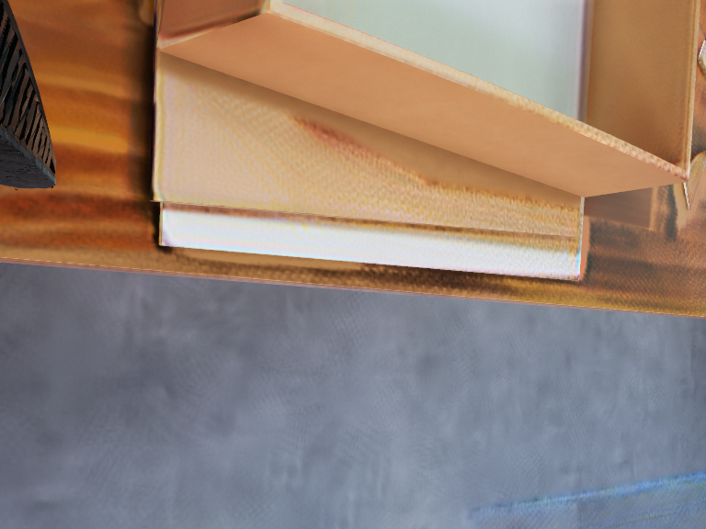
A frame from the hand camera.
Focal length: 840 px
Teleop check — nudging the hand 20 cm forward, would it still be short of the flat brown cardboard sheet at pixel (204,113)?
no
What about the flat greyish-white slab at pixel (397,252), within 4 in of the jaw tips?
no
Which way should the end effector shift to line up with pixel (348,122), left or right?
right
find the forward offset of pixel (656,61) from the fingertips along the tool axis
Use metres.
0.252 m
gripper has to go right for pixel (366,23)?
yes
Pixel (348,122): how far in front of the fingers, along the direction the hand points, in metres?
0.156 m
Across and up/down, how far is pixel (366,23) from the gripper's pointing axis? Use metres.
0.062 m right / 0.143 m up
